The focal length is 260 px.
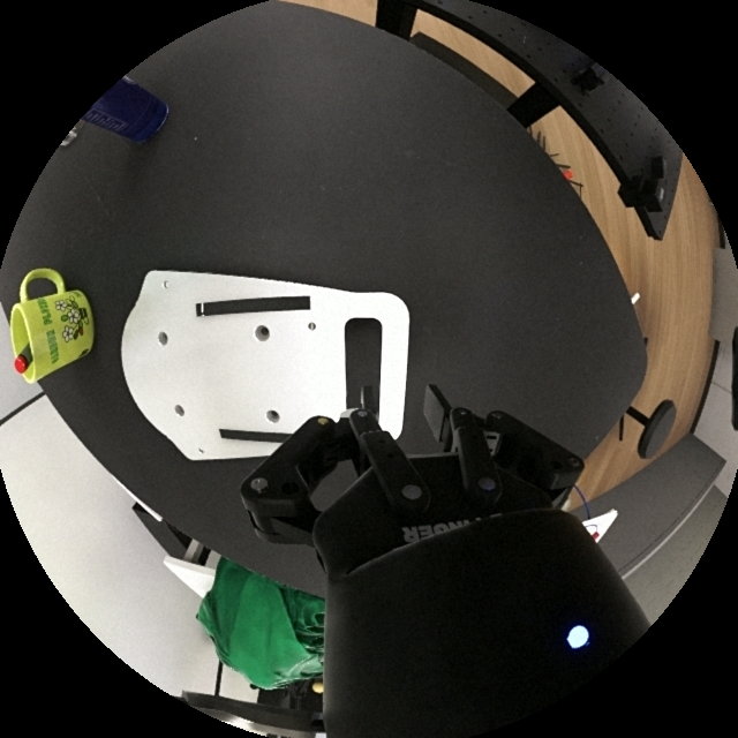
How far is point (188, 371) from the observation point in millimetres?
191

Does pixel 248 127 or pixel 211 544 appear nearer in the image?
pixel 248 127

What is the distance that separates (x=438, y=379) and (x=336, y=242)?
0.141 meters

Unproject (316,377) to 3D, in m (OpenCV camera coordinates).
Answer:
(-0.040, 0.007, 0.197)

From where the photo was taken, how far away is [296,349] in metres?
0.189

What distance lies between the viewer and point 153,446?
0.241 m

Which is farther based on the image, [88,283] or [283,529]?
[88,283]

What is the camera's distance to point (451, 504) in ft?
0.241

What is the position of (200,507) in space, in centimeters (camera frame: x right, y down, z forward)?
(-23.3, 19.2, 27.6)

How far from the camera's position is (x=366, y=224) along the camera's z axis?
0.580ft

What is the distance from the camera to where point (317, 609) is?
35.4cm

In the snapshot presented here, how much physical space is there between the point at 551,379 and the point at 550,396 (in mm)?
19

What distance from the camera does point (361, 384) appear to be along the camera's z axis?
22.1 cm

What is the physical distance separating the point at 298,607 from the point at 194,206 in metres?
0.648

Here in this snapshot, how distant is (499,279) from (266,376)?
0.675 ft

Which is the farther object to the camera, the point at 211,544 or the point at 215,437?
the point at 211,544

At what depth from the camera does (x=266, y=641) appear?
0.296m
